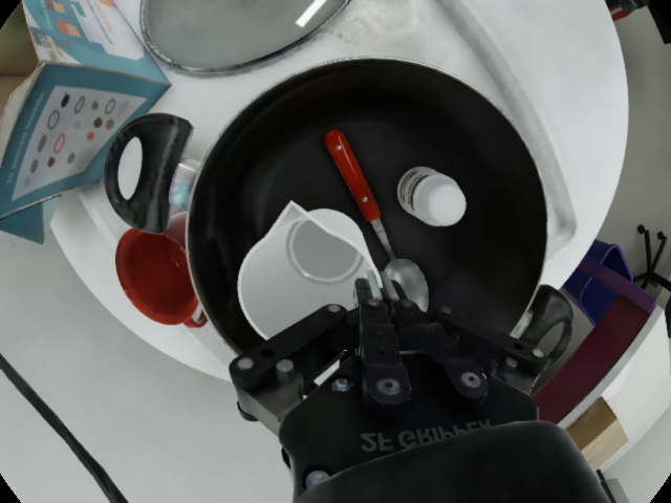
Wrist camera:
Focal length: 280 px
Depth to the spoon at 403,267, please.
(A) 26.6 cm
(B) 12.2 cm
(A)
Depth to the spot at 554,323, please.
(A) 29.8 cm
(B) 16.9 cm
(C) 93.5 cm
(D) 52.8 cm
(B)
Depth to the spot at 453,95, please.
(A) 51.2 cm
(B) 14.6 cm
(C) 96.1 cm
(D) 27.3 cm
(B)
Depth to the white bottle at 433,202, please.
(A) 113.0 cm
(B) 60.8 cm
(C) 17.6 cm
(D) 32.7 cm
(C)
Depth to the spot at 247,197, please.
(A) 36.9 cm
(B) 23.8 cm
(B)
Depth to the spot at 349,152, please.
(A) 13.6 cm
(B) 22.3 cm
(B)
